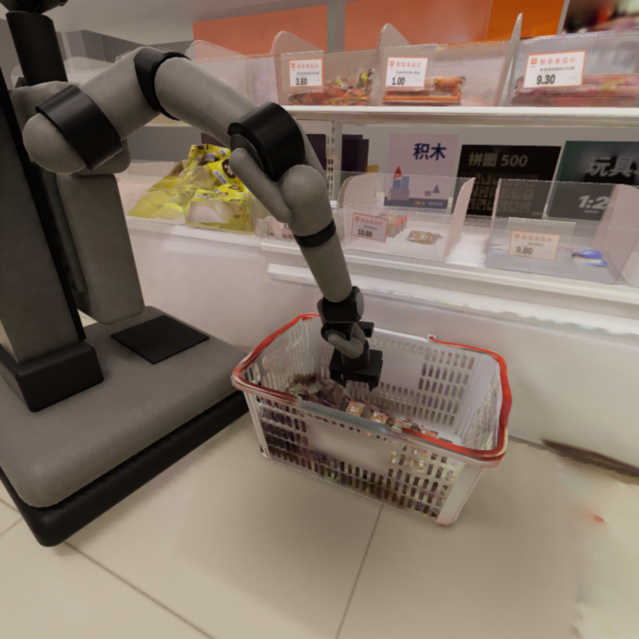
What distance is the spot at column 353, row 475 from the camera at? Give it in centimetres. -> roughly 70.2 cm
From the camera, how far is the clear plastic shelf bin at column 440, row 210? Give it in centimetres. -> roughly 97.8 cm
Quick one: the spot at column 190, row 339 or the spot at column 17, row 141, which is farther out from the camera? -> the spot at column 190, row 339
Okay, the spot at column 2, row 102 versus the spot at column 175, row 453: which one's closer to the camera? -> the spot at column 2, row 102
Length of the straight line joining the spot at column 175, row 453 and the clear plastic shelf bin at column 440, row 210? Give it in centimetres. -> roughly 86.3 cm
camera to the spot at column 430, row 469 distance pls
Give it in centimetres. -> roughly 71.8 cm
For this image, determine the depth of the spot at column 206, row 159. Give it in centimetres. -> roughly 117.9 cm
